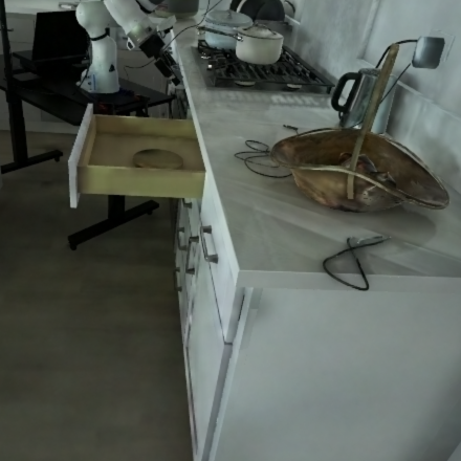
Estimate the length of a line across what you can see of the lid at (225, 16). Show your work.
True span ≈ 23.5 cm
Edges: (205, 15), (252, 19)
Apparent span = √((252 - 205)² + (19 - 15)²) = 47 px
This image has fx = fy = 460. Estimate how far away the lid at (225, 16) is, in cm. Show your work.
Distance = focal length × true span / apparent span = 460 × 23.5 / 47 = 230.0 cm
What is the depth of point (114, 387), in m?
1.70
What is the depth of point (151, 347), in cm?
187.5
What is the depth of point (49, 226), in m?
2.57
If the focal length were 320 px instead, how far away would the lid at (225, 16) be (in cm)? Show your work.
Distance = focal length × true span / apparent span = 320 × 23.5 / 47 = 160.0 cm
